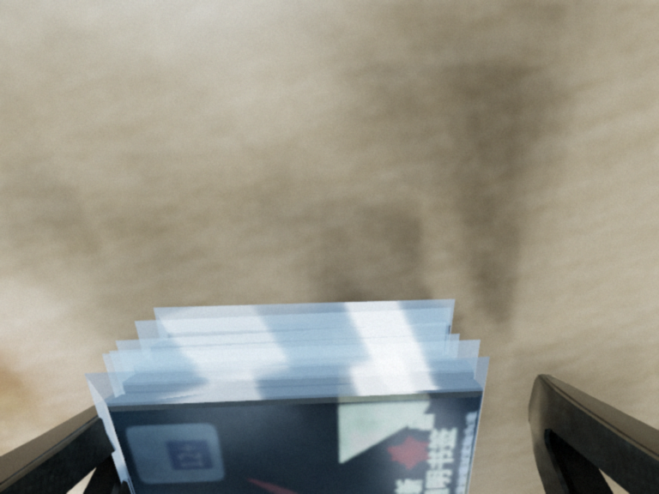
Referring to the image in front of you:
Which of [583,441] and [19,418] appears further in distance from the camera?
[19,418]

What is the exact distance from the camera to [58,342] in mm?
103

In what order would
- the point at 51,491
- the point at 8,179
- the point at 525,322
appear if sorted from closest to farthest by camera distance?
the point at 51,491, the point at 8,179, the point at 525,322

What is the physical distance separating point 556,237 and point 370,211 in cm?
4.9

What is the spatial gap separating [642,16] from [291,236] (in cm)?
8.9

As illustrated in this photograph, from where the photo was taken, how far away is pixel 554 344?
0.11m

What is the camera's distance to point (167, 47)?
3.07 inches

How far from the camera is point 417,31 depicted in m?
0.08

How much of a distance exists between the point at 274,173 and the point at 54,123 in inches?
1.89

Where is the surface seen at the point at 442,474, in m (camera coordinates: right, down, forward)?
(0.024, 0.049, 0.082)

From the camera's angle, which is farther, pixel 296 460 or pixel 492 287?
pixel 492 287

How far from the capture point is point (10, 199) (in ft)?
0.29

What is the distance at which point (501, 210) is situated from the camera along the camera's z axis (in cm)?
9.4

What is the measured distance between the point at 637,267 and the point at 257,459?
0.351 feet

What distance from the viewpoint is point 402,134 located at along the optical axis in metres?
0.09

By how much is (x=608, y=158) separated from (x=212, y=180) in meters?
0.09

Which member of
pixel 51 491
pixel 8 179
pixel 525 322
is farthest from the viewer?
pixel 525 322

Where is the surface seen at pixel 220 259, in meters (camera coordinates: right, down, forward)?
(-0.028, 0.003, 0.096)

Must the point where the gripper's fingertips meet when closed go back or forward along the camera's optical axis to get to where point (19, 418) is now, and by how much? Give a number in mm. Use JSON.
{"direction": "forward", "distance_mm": 18}

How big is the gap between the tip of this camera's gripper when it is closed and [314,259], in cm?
3.6

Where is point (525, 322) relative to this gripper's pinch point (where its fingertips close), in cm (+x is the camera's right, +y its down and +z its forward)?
(5.3, -1.8, 1.3)

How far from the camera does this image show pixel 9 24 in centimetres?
7.5

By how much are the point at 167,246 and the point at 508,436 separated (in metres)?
0.12

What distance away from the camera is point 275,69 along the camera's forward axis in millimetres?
80

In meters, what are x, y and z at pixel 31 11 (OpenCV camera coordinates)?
(-0.058, -0.046, 0.075)

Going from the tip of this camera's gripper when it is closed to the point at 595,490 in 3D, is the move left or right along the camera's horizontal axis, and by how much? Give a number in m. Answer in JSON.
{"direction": "right", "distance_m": 0.053}
